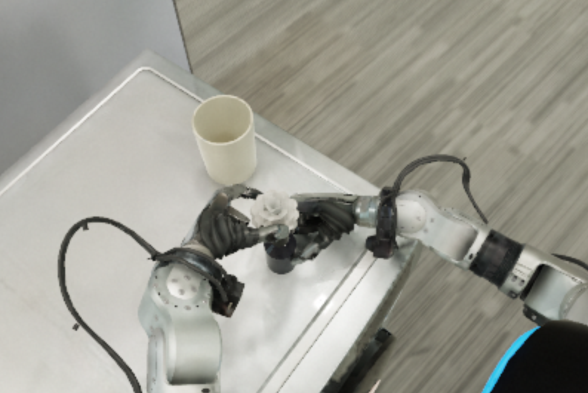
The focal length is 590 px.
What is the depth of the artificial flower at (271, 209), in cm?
67.8
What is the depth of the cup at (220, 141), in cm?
79.7
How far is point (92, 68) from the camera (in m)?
1.265
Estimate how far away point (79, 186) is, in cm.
87.5
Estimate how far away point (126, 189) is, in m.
0.868
